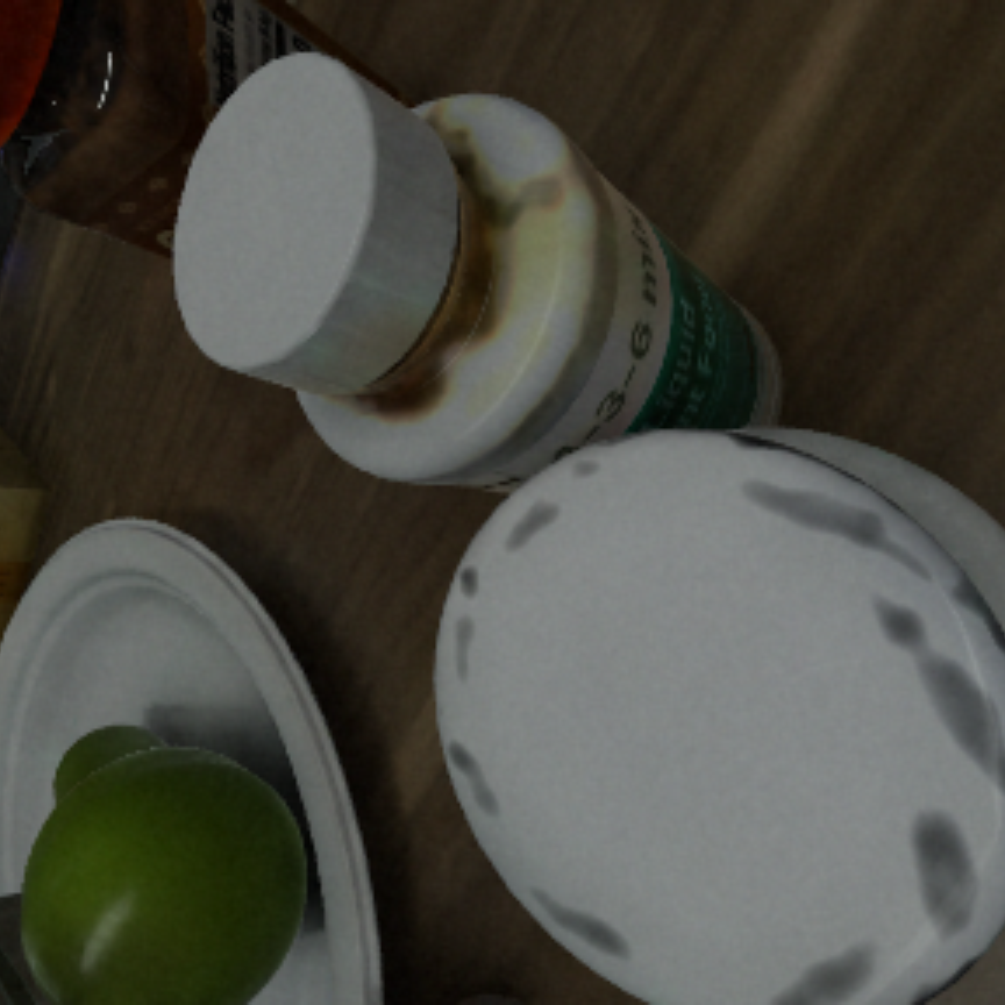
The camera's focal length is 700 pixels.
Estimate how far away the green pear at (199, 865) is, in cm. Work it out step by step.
Actual size: about 6.1 cm
Endpoints: (24, 865), (307, 865)
Size in pixels = 307 - 24 = 283 px
Depth = focal length * actual size / size in pixels = 700 * 6.1 / 283 = 15.1 cm
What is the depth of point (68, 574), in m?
0.240
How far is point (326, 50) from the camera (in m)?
0.142
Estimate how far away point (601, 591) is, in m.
0.051
